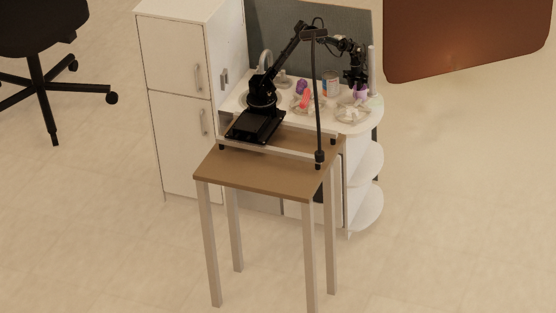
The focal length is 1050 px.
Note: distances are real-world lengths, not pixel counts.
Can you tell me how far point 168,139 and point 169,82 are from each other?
26.9 centimetres

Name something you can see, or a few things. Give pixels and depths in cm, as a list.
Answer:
- spout (267, 52): 382.2 cm
- freezer door (181, 71): 375.5 cm

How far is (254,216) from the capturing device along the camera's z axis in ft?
13.450

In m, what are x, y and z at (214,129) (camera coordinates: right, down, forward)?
(-0.235, -0.101, 3.861)

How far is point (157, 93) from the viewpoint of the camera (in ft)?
12.672

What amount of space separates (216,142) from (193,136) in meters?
0.496

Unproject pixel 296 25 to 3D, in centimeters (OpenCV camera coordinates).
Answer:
(6.3, -43.9, 350.7)

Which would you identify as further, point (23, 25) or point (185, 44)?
point (23, 25)

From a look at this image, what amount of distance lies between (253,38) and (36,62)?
1163 millimetres

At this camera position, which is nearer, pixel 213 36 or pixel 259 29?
pixel 213 36

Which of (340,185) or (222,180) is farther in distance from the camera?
(340,185)

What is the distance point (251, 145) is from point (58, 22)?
143.8 centimetres

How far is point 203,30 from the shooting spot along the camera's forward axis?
3.612 m

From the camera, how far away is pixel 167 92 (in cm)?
384.9

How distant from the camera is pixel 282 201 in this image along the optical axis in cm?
407.7

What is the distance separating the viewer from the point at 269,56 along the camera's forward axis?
152.13 inches

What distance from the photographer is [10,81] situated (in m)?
4.815

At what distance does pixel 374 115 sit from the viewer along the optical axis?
12.249 ft
